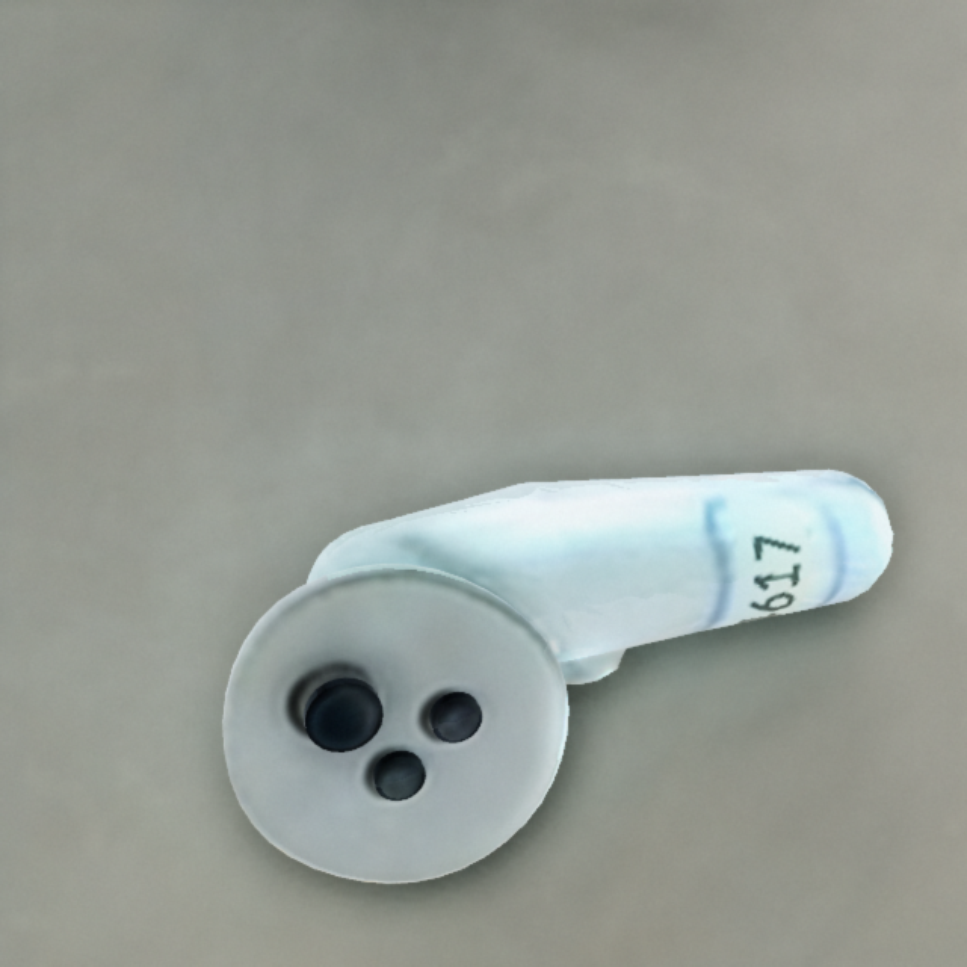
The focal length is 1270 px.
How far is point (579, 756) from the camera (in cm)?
25.1
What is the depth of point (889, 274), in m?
0.292
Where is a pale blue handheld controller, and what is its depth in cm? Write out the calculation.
Location: (460, 697)
Edge pixels: (246, 812), (730, 474)
Size in pixels = √((730 − 246)² + (812 − 474)²) = 590 px
Physical size ≈ 10.8 cm
Distance = focal length × physical size ÷ size in pixels = 1270 × 10.8 ÷ 590 = 23.2 cm
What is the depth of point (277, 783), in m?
0.219
